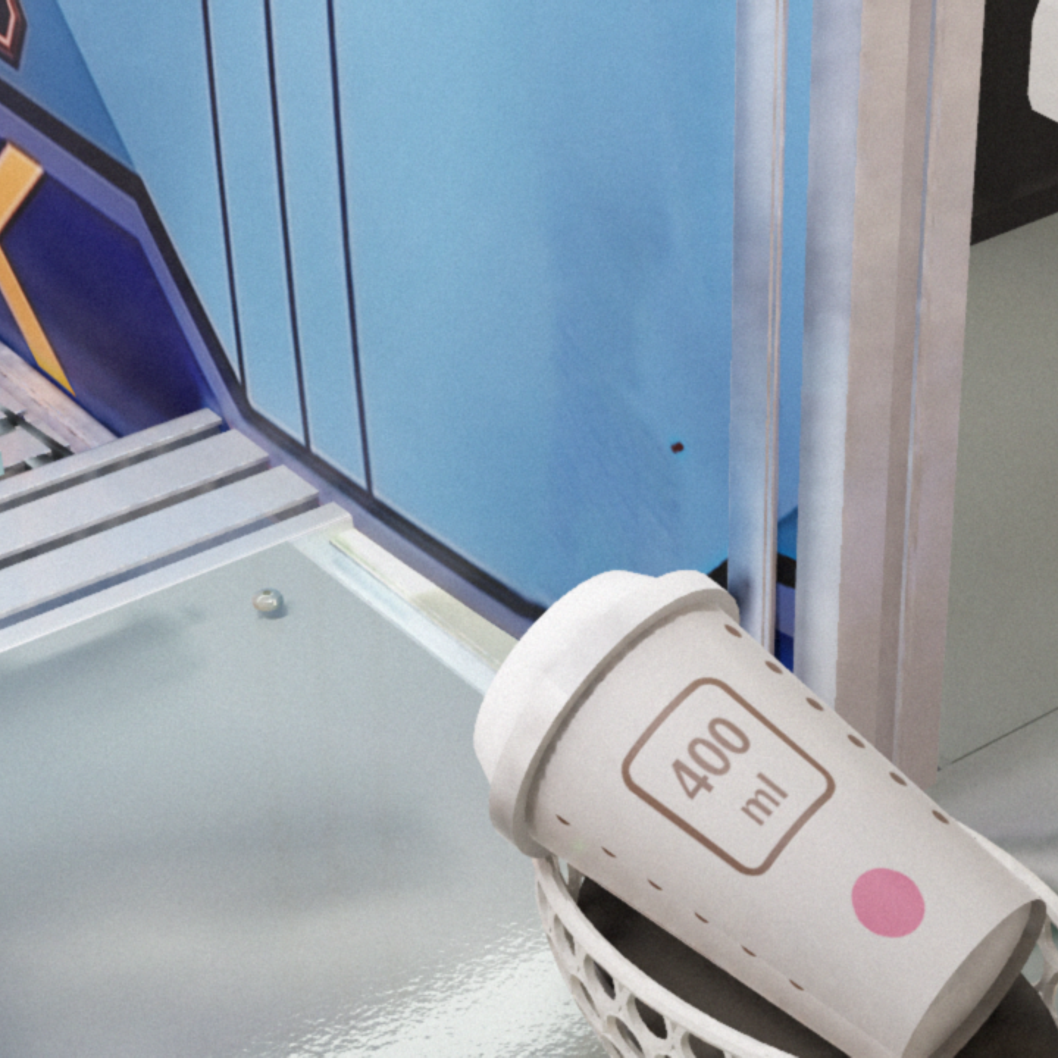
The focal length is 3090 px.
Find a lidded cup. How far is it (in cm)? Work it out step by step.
Position in the image: (722, 835)
Edge pixels: (520, 639), (990, 1014)
Size in pixels = √((990 − 520)² + (1014 − 639)²) = 601 px
Physical size ≈ 14.7 cm
Distance from the camera = focal length × physical size / size in pixels = 3090 × 14.7 / 601 = 75.6 cm
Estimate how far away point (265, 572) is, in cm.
98.5
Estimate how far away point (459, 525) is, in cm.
96.4
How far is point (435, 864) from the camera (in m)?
0.867
